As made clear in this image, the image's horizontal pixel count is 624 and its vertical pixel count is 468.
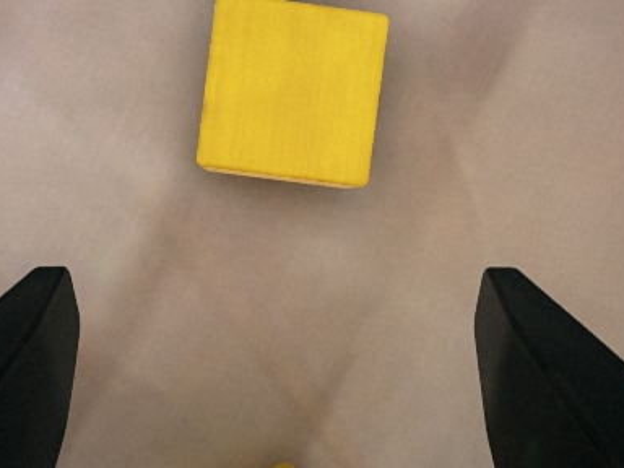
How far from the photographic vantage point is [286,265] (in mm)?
176

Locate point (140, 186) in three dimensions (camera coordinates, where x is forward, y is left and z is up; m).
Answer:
(0.173, 0.035, 0.010)

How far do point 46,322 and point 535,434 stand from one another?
0.056m

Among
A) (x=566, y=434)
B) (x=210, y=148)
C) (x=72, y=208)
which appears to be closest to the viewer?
(x=566, y=434)

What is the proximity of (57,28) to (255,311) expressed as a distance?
0.231 ft

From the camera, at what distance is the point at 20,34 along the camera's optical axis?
170 millimetres

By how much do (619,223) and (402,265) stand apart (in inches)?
1.85

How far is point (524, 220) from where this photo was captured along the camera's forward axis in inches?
7.06

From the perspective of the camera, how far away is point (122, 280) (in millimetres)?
173

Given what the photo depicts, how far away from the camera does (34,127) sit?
6.72 inches

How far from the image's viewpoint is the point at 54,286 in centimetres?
10.2

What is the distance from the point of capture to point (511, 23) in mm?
177

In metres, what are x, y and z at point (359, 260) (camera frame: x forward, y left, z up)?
(0.177, -0.010, -0.006)

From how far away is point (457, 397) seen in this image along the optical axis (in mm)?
180

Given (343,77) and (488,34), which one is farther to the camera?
(488,34)

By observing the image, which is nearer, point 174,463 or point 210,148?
point 210,148
